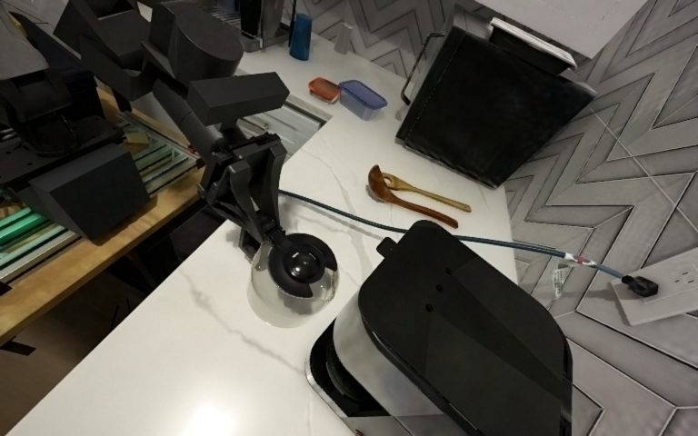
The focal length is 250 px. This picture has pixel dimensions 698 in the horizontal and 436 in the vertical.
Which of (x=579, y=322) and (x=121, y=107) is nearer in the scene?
(x=579, y=322)

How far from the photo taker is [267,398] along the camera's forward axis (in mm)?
325

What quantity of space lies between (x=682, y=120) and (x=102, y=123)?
106.8 centimetres

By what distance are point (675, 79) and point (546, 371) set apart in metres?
0.671

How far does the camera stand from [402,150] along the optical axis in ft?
2.666

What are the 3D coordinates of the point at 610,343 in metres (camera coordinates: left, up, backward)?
(-0.389, -0.187, -0.369)

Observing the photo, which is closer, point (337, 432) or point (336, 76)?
point (337, 432)

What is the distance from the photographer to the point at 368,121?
0.863m

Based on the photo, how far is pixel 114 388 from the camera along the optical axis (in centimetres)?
28.8

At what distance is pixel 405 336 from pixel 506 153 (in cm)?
75.3

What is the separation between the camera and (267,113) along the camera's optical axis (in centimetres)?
90.4

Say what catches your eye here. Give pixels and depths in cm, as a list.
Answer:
- glass coffee pot [297, 293]: 29.9 cm
- black coffee maker [460, 356]: 17.1 cm
- black microwave [470, 81]: 63.3 cm
- blue cylinder [303, 19]: 90.6 cm

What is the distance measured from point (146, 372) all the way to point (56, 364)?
1.090 m

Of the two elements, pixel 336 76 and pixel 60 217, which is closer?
pixel 60 217

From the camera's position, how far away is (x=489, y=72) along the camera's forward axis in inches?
23.96

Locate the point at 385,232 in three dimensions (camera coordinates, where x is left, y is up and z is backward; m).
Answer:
(-0.084, -0.032, -0.569)

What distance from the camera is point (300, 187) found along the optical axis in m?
0.572

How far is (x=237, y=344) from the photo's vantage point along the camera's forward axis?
35.1cm
